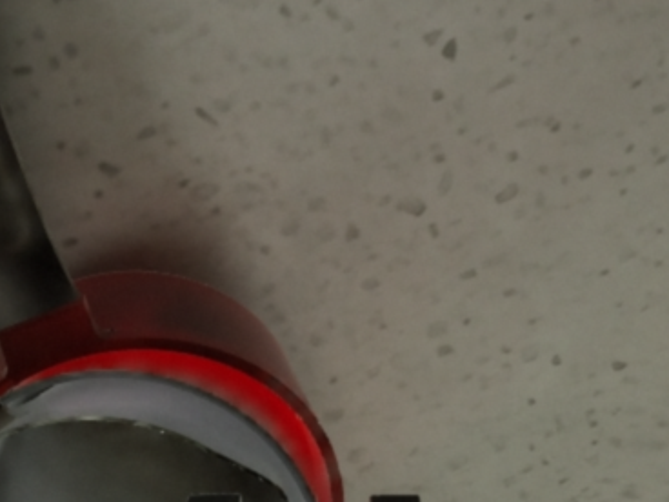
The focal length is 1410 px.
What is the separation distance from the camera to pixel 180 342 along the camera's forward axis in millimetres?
204

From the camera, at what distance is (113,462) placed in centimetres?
21.5

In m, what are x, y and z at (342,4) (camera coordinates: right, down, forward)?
(0.001, -0.040, 0.226)

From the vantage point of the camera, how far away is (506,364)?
277 millimetres

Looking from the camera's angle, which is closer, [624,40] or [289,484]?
[289,484]

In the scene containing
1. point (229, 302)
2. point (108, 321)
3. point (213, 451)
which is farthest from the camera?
point (229, 302)

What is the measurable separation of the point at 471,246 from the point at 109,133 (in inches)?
2.87

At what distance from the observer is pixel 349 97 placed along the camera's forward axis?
0.235 metres

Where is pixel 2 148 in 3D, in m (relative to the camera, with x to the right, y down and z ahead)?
(-0.046, -0.014, 0.193)

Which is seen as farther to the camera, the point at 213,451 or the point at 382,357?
the point at 382,357

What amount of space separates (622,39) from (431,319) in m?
0.062

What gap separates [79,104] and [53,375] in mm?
45

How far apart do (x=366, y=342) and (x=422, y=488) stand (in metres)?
0.040

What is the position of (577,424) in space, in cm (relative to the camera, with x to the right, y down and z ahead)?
(5.0, 3.6, 29.2)

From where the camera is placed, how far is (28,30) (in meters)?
0.210

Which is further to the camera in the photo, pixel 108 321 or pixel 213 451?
pixel 108 321

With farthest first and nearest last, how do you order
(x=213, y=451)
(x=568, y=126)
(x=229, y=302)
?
(x=568, y=126)
(x=229, y=302)
(x=213, y=451)

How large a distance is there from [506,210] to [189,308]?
6.9 centimetres

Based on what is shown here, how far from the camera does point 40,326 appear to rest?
0.201 m

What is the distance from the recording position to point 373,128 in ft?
0.785

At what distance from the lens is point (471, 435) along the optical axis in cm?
28.3

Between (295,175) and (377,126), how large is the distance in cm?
1.6

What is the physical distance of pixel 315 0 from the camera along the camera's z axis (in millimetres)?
224
